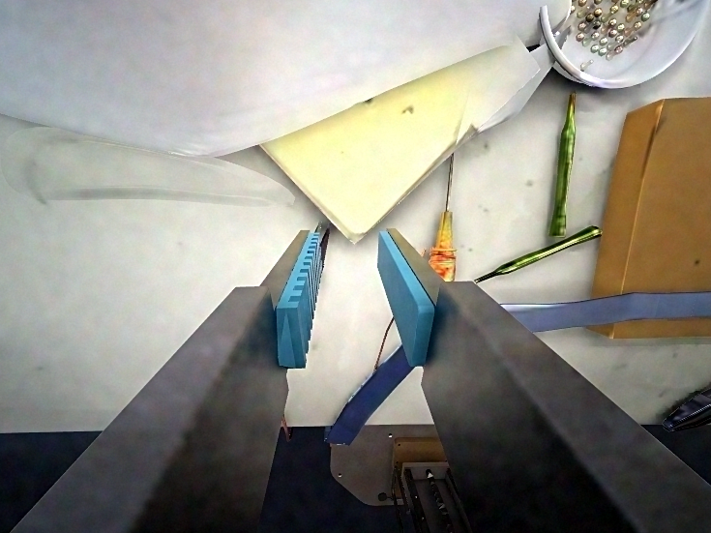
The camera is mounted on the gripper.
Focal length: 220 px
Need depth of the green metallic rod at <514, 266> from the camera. about 174 millimeters
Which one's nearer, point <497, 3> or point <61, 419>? point <497, 3>
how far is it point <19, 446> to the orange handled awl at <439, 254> about 1948 millimeters
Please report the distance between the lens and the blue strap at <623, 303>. about 171 millimeters
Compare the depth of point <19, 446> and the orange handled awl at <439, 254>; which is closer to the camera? the orange handled awl at <439, 254>
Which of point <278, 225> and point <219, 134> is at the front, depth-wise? point <219, 134>
